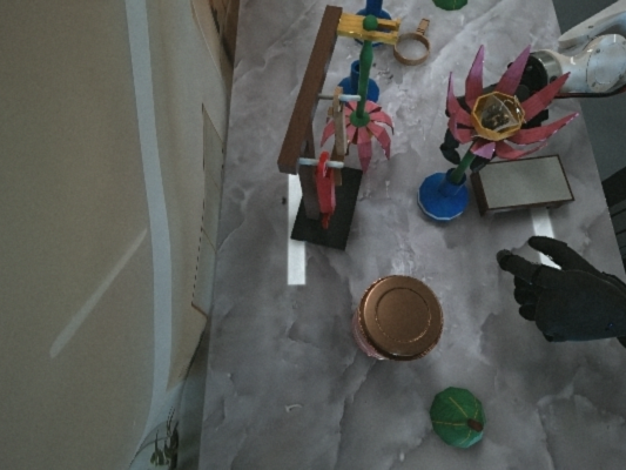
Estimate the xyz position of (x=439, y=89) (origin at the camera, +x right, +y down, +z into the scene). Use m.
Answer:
(0.260, -0.297, 0.738)

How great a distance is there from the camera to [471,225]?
25.40 inches

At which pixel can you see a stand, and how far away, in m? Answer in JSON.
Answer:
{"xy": [310, 213], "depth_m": 0.630}

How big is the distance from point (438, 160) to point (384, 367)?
39.1 cm

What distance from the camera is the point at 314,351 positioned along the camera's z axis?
1.946 feet

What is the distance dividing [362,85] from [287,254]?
303mm

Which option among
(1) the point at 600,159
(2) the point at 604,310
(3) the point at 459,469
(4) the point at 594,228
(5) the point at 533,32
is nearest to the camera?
(2) the point at 604,310

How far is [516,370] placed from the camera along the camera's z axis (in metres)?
0.567

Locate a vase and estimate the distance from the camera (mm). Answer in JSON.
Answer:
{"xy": [444, 195], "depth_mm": 608}

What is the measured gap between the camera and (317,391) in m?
0.574

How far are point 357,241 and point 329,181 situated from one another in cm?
26.4

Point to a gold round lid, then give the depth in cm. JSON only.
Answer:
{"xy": [417, 310], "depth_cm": 41.6}

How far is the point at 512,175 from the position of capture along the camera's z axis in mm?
627

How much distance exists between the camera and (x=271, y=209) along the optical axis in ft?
2.216

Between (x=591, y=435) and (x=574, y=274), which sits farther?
(x=591, y=435)

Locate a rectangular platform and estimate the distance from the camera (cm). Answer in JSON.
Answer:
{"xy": [515, 181], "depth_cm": 62.3}

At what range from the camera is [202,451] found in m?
0.557

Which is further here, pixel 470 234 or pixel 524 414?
pixel 470 234

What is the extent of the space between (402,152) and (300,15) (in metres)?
0.409

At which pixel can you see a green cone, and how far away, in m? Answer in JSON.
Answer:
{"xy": [451, 410], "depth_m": 0.519}

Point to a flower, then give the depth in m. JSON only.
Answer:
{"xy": [471, 88], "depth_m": 0.447}

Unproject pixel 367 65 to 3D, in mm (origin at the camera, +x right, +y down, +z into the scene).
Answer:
(72, -225, 481)

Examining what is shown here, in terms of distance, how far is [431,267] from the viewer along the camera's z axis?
62.5cm
